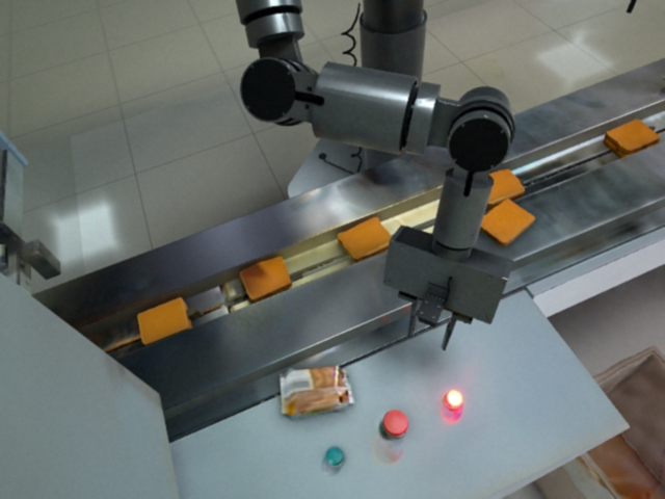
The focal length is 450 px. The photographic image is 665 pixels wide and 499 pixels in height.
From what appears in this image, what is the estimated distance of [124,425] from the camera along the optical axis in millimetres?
412

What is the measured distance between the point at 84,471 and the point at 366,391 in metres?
0.479

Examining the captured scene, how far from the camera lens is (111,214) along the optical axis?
6.744 feet

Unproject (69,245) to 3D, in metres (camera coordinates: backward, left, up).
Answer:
(-1.971, 1.153, 0.016)

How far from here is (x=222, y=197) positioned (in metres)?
2.058

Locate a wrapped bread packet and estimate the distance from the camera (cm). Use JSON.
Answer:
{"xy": [304, 389], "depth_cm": 71.6}

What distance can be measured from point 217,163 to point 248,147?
17.6 cm

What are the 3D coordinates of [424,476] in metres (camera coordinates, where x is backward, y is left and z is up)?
(-0.655, -0.134, -0.330)

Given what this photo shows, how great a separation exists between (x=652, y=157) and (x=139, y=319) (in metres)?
1.049

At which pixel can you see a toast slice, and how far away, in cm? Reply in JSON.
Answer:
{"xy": [276, 272], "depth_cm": 84.7}

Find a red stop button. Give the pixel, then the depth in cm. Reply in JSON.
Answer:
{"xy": [393, 425], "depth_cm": 66.8}

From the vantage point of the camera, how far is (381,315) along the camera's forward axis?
0.766 meters

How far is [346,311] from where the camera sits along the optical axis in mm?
776

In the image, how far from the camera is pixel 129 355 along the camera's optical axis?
0.767 metres

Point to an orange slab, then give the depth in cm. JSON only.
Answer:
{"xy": [630, 134], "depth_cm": 96.5}

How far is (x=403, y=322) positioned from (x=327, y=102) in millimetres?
440

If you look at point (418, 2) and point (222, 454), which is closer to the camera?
point (222, 454)

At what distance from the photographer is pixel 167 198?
6.840 ft

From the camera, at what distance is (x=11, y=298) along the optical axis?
1.037 ft

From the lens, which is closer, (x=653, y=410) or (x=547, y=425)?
(x=547, y=425)

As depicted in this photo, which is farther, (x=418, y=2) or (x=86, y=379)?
(x=418, y=2)
